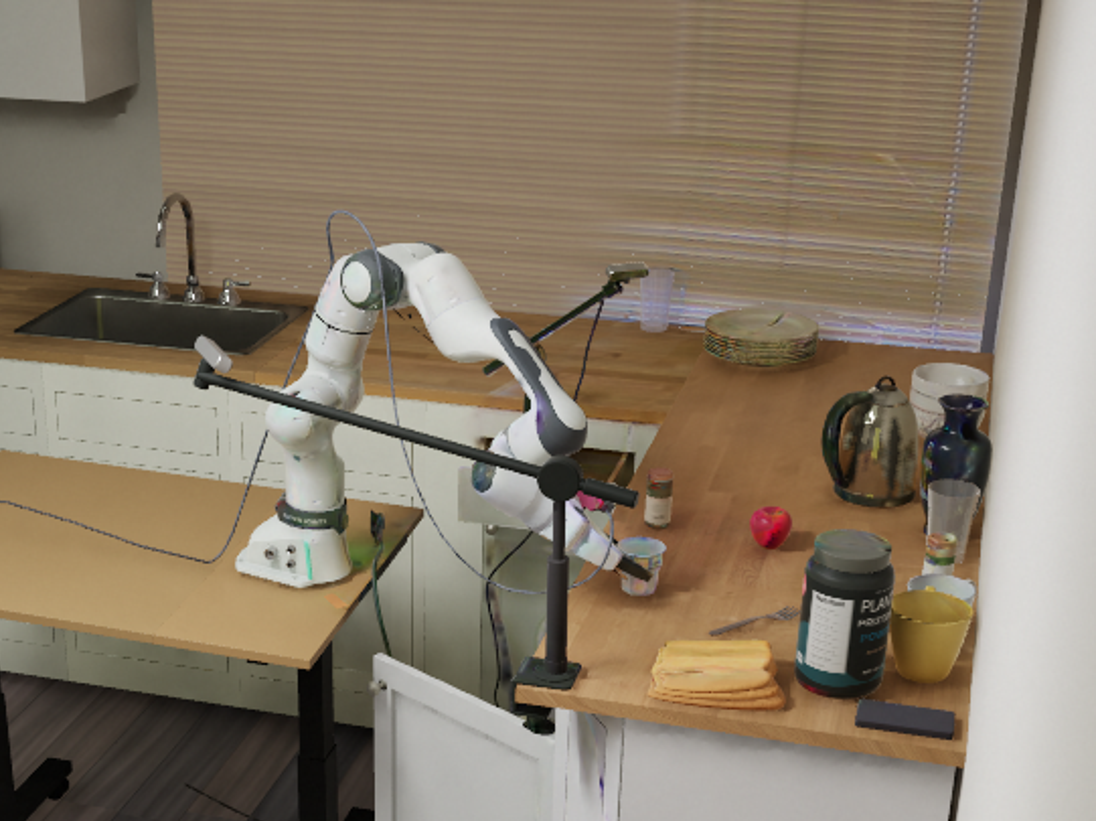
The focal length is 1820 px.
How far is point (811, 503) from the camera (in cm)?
349.2
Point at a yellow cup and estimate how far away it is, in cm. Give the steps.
Location: (928, 625)
Opposite edges: (908, 678), (937, 592)
Size in pixels = √((937 - 908)² + (678 - 592)²) = 91 px
True size ≈ 15.0 cm
Distance = focal length × true size / size in pixels = 1820 × 15.0 / 91 = 300.0 cm
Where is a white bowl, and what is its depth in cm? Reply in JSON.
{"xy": [934, 382], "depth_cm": 382.1}
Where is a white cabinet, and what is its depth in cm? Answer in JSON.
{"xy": [590, 777], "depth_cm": 295.1}
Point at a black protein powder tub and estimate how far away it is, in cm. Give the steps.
Location: (837, 611)
Opposite edges: (798, 623), (889, 633)
Size in pixels = √((889 - 798)² + (633 - 623)²) = 92 px
True size ≈ 13.4 cm
Distance = focal length × true size / size in pixels = 1820 × 13.4 / 92 = 265.1 cm
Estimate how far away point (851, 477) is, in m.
3.473
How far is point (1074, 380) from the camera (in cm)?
134.1
